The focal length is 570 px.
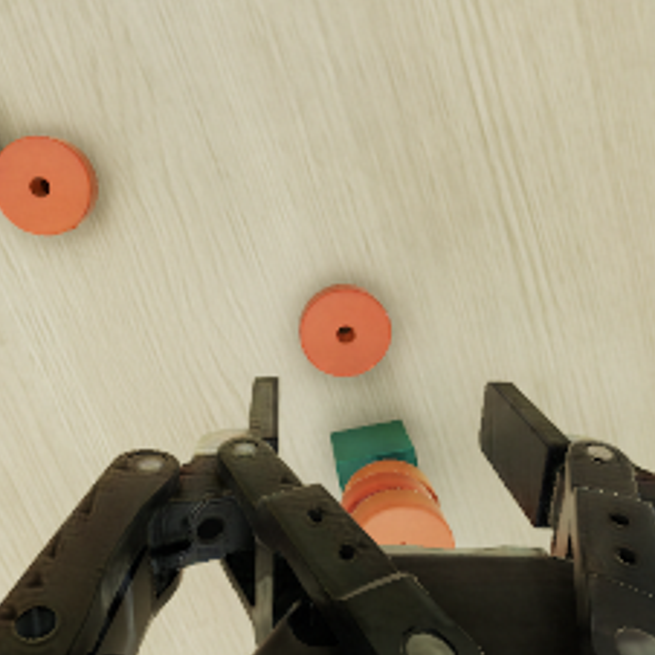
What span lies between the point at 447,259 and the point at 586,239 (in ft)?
0.180

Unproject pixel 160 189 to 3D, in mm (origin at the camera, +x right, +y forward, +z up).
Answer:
(-65, 210, 54)

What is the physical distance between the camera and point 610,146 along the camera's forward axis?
0.222 m

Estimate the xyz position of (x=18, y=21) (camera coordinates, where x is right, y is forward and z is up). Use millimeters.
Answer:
(-111, 186, 110)

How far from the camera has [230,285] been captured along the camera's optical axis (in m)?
0.225

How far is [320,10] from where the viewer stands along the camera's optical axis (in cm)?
19.5

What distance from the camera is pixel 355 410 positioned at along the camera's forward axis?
0.812ft

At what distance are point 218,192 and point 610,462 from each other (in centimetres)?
15.5

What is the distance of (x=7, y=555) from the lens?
0.255 metres

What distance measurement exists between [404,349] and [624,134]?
0.116 m

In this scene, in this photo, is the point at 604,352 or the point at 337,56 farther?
the point at 604,352

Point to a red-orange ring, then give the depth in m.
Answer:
(372, 328), 0.225 m

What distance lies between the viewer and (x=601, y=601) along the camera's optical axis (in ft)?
0.259

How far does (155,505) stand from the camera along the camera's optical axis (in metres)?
0.102

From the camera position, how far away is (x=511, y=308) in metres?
0.239

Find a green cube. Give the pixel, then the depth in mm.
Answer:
(349,444), 237 mm
